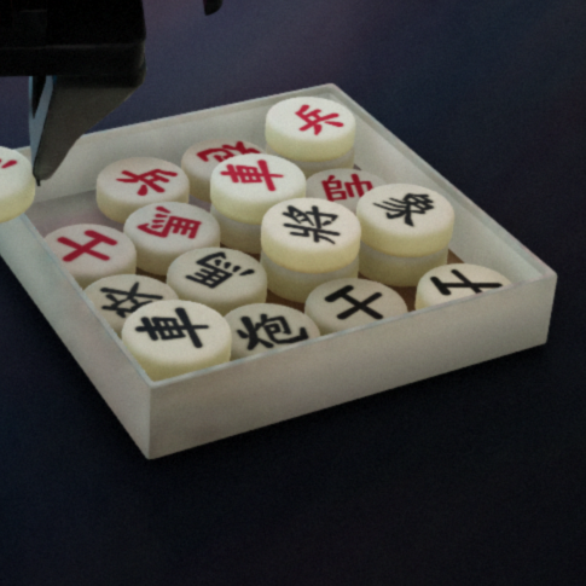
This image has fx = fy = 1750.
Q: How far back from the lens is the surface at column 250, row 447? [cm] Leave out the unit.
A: 42
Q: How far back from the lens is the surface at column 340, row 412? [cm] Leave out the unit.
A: 44
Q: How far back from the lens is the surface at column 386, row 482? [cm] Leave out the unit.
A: 41
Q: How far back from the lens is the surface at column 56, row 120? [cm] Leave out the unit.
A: 39
